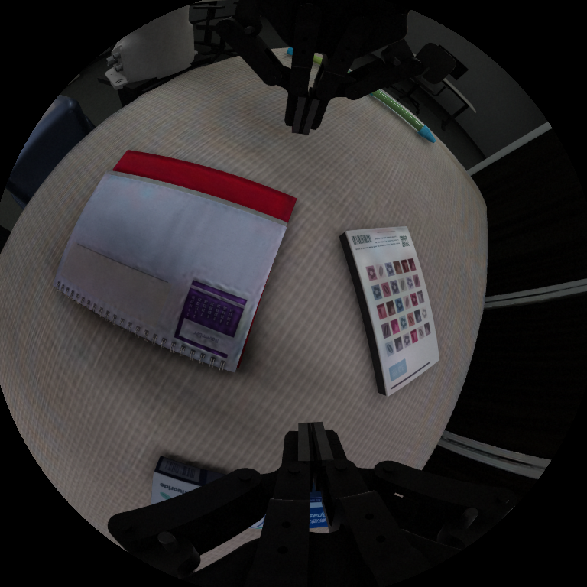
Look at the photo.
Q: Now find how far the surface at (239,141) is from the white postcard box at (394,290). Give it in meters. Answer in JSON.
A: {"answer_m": 0.239}
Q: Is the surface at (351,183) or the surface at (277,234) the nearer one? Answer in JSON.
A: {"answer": "surface at (277,234)"}
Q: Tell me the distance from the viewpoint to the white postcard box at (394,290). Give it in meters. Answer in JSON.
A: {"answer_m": 0.200}
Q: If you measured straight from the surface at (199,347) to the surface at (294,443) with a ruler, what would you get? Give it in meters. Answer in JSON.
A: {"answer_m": 0.100}
